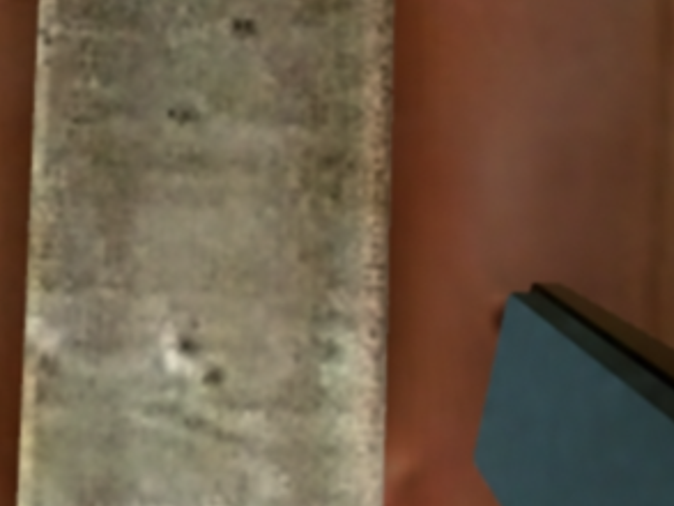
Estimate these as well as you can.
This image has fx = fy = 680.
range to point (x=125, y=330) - 8.5 cm
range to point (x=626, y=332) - 6.9 cm
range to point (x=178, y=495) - 8.2 cm
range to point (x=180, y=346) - 8.6 cm
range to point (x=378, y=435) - 8.8 cm
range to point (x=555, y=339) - 7.1 cm
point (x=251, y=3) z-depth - 9.6 cm
